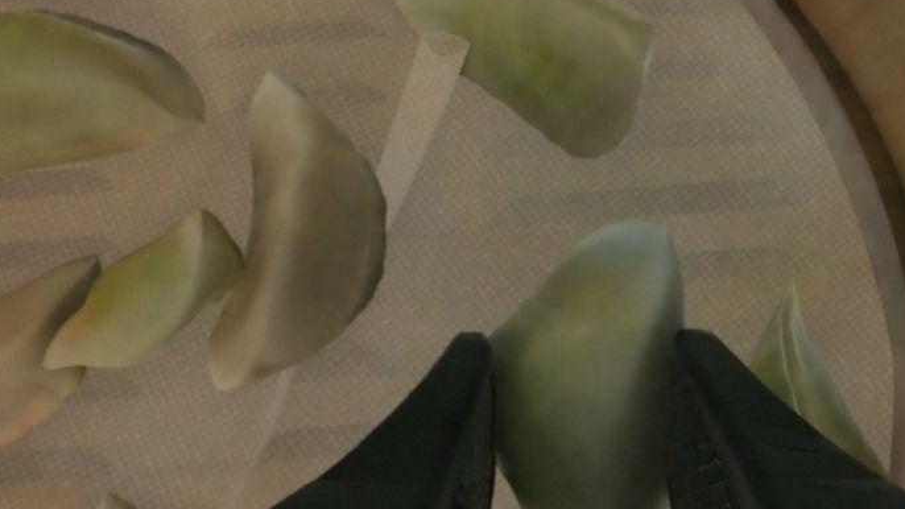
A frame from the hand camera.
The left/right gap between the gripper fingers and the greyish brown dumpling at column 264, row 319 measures 2.0 in to the left.
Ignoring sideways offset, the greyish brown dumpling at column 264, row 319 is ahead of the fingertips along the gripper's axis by 0.5 in.
